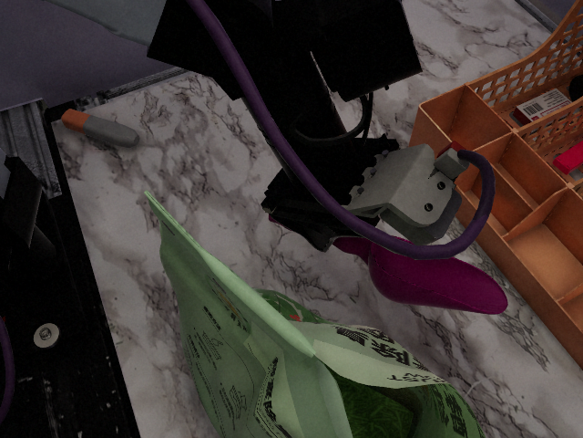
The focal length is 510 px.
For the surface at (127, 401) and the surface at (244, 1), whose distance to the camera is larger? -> The surface at (127, 401).
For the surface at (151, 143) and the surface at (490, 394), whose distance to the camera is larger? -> The surface at (151, 143).
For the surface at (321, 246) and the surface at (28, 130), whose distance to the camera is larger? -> The surface at (28, 130).
